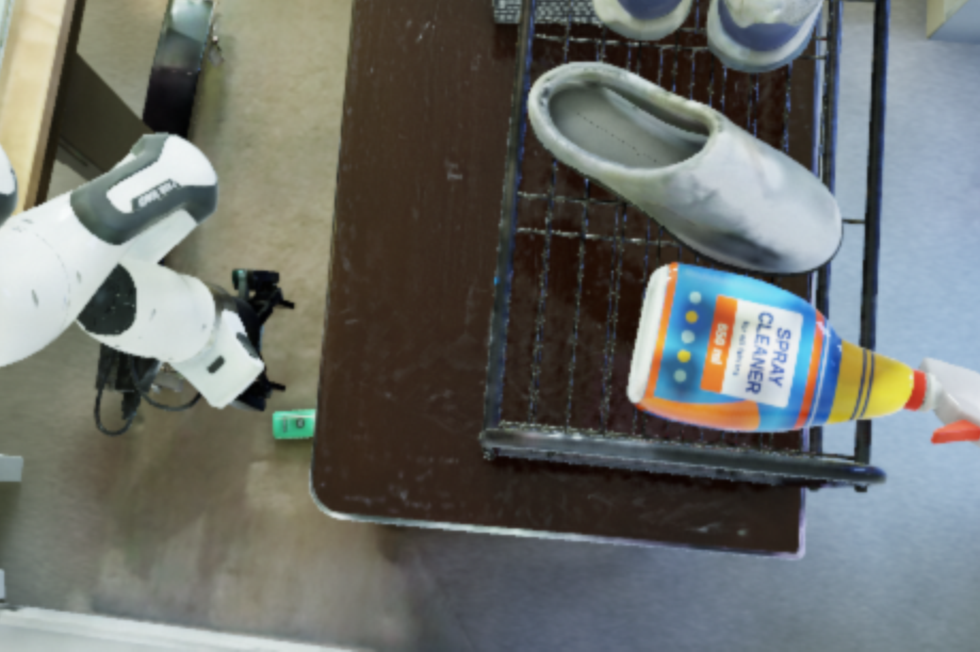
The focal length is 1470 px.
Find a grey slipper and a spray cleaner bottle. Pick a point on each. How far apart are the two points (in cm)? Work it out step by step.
Grey slipper: at (710, 158), depth ~ 109.9 cm
Spray cleaner bottle: at (761, 369), depth ~ 109.3 cm
Gap across the image ~ 16.1 cm
Depth gap = 109.9 - 109.3 = 0.6 cm
Straight-line distance = sqrt(gap across the image**2 + depth gap**2) = sqrt(16.1**2 + 0.6**2) = 16.1 cm
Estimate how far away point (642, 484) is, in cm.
145.5
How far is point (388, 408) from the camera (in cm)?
149.3
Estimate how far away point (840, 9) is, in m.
1.37
